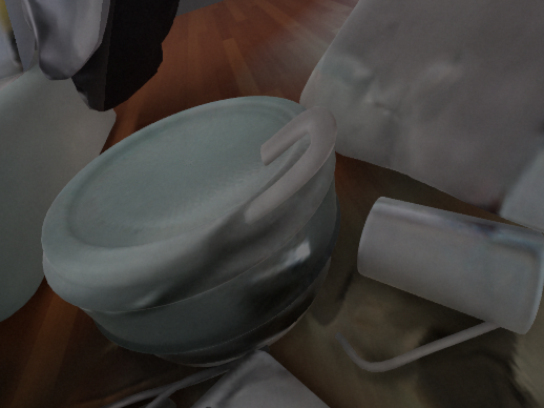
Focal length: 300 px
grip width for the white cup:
45 mm
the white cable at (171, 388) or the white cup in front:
The white cup
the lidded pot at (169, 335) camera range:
130 mm
